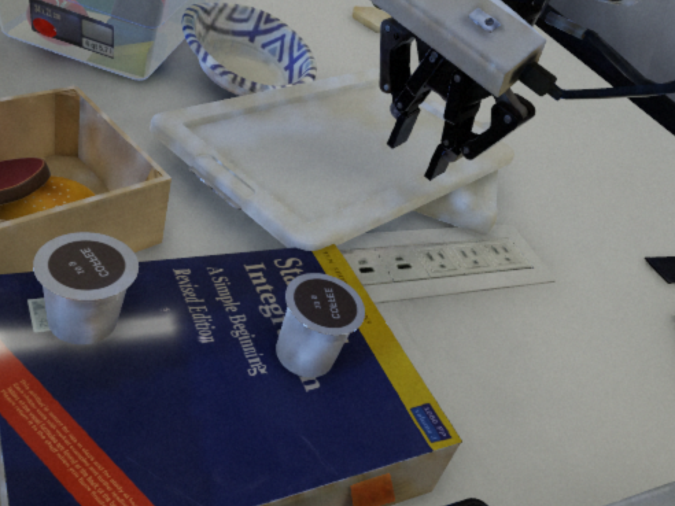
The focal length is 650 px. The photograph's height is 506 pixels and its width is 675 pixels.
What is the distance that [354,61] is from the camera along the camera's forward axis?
856 millimetres

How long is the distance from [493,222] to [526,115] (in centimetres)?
16.6

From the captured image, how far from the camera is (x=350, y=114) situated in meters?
0.675

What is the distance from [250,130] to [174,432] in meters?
0.329

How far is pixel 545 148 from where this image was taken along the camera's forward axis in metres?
0.824

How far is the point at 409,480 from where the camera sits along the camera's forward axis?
1.267 ft

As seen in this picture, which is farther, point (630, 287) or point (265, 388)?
point (630, 287)

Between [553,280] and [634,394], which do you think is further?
[553,280]

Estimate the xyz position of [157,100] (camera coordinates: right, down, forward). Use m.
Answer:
(-0.181, -0.153, 0.653)

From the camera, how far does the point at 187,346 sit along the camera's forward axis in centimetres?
38.3

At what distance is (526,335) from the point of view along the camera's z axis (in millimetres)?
549

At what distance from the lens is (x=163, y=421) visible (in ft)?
1.121

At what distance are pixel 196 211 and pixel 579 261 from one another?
381 millimetres

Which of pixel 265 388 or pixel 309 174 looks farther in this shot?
pixel 309 174

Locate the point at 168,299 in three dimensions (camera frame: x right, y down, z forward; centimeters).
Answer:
(-10.6, 2.9, 40.6)

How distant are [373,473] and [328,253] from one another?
0.589 ft

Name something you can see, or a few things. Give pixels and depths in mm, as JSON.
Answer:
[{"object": "white tapered container", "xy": [327, 317], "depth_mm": 367}]

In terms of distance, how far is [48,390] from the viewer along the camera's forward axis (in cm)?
33.6
